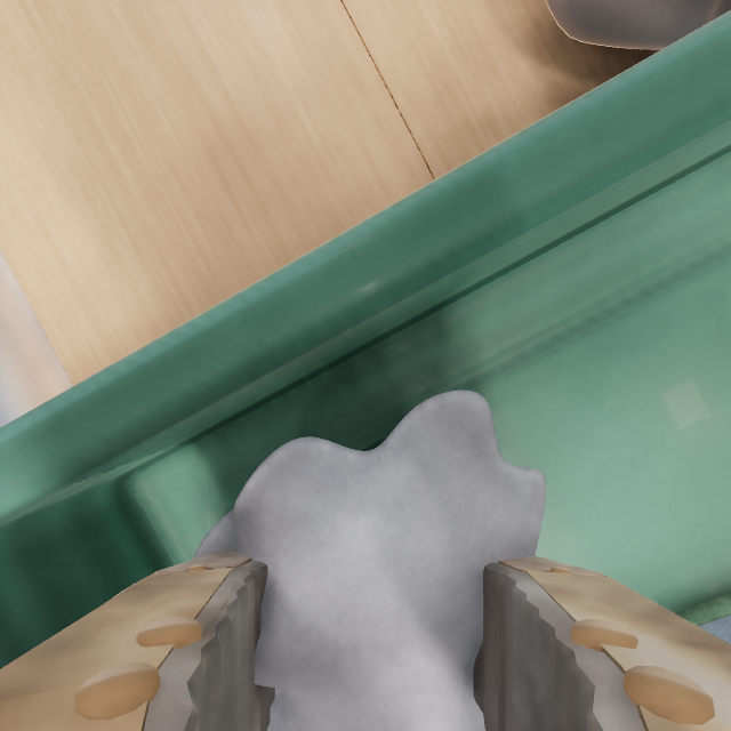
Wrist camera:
Operator: in the picture how much farther away the spot at (137,216) is than the spot at (302,712)
Tell me briefly.
Robot: 7.3 cm, approximately.
Operator: Is the spot at (207,607) nearer the camera than the spot at (532,460) is? Reply YES or NO.
Robot: YES
Operator: Which one is less deep in the scene, the spot at (714,284) or the spot at (351,237)? Tell me briefly.
Robot: The spot at (351,237).
Operator: Guess how far the spot at (573,430) is from the lens. Tell me briefly.
Robot: About 14.7 cm from the camera.
Operator: What's the straight distance from the spot at (532,460) over to the spot at (302,712)? Tell me briefly.
Robot: About 9.7 cm, straight-line.
